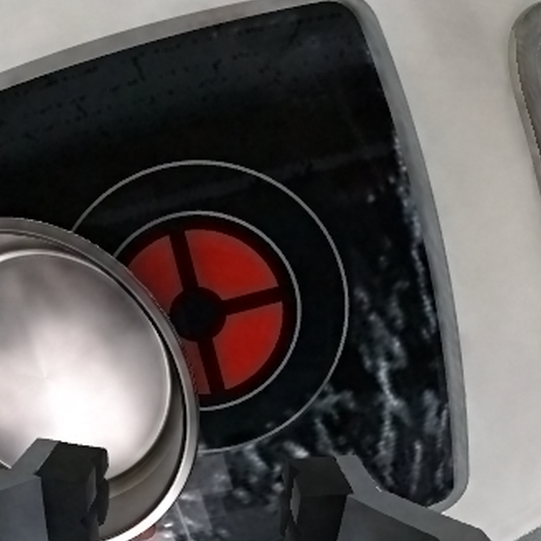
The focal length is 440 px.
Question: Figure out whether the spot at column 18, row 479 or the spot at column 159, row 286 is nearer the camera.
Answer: The spot at column 18, row 479.

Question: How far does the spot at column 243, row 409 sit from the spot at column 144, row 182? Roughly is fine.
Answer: 8 cm.

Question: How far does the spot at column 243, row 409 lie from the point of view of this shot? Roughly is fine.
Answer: 13 cm.

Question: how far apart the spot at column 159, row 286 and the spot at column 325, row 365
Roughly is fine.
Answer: 6 cm.

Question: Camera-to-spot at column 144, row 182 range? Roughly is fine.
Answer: 12 cm.

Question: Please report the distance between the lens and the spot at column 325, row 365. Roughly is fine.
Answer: 13 cm.

